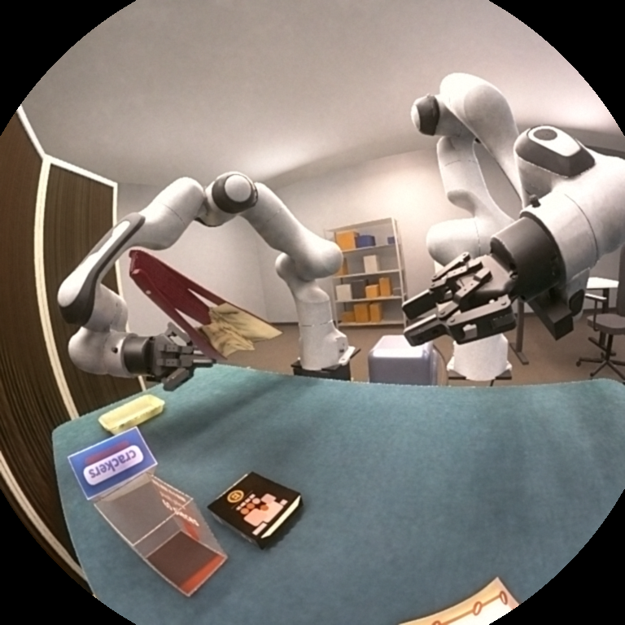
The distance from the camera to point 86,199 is 748 mm.
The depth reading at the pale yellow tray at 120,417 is 501 mm.
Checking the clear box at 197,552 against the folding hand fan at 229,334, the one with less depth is the clear box.
